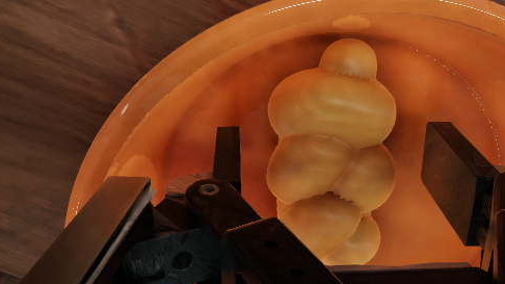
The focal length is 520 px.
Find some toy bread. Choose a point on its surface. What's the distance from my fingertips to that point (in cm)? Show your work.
Where the fingertips would meet: pixel (329, 144), depth ≈ 17.3 cm
Toy bread: pixel (313, 130), depth ≈ 14.8 cm
Ahead = object depth - fingertip depth = 14.8 - 17.3 = -2.5 cm
Right of the fingertips ≈ -0.8 cm
Down from the fingertips ≈ -0.6 cm
Total distance = √(ahead² + right² + down²) = √((-2.5)² + (-0.8)² + (-0.6)²) = 2.7 cm
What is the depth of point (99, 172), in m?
0.131
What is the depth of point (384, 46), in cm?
16.5
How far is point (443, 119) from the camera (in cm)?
17.6
